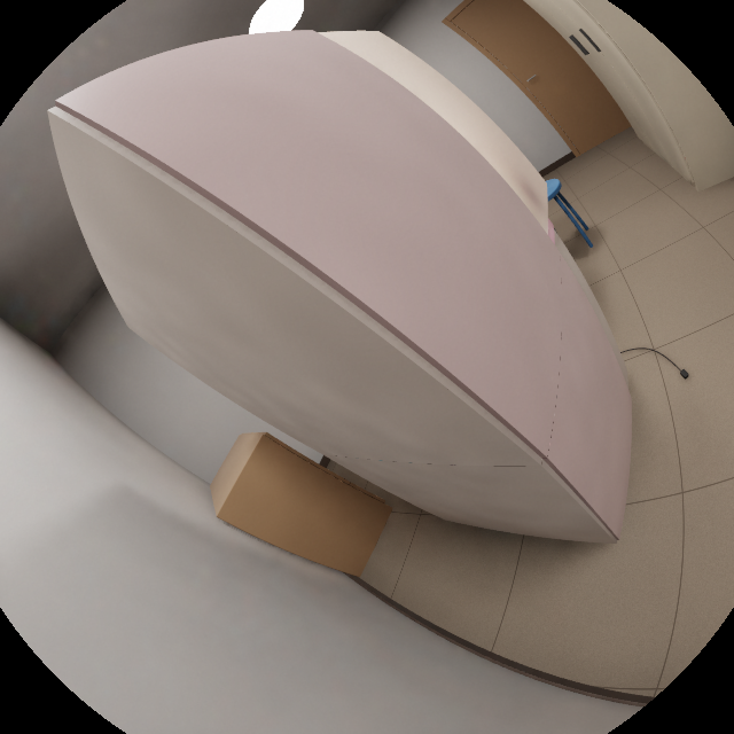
Input: How far away does the spot at (362, 357) sit from the point where this was shot (cm)? Digits only.
Output: 31.2
Input: Okay, the spot at (655, 523) versus the spot at (688, 350): which one's closer to the camera?
Output: spot at (655, 523)
Input: Of the two, the spot at (342, 299) and the spot at (414, 668), which one is farther back?
Output: spot at (414, 668)
Input: What's farther from the viewpoint: the spot at (348, 187) or the spot at (496, 600)?
Output: spot at (496, 600)
